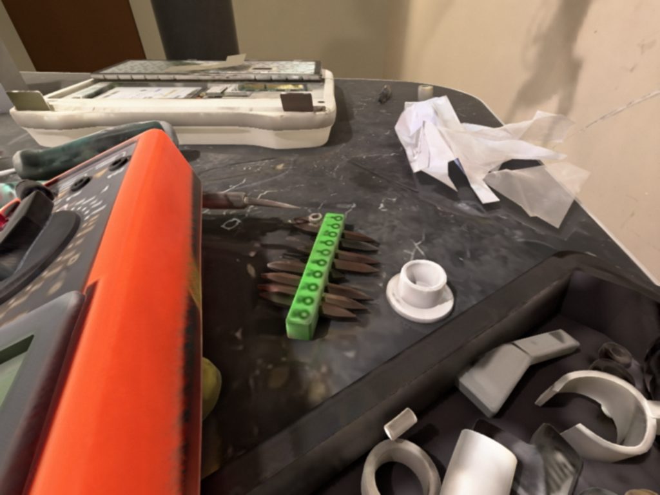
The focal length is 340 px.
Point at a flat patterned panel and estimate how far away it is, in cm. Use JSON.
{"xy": [148, 69], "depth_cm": 39.1}
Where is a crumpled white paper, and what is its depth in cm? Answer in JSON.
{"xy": [543, 195], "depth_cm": 21.5}
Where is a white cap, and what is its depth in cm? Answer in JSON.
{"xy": [429, 296], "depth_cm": 14.7}
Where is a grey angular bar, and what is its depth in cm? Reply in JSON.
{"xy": [477, 379], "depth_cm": 11.7}
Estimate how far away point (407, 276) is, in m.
0.160
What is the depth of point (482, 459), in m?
0.088
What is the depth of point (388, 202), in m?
0.228
